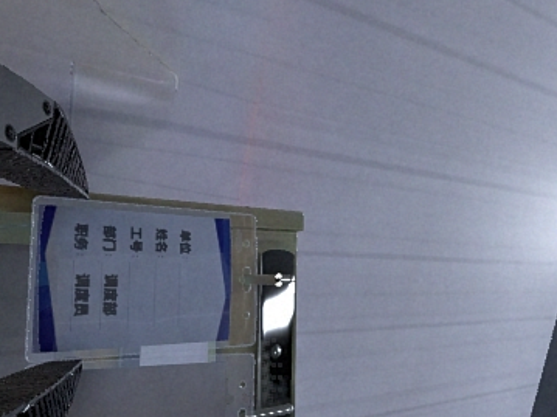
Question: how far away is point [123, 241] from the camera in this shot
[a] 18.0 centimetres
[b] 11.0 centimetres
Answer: [a]

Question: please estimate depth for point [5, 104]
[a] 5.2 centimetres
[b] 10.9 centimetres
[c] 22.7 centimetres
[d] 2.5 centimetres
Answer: [b]

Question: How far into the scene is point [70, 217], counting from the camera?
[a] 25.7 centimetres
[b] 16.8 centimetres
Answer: [b]

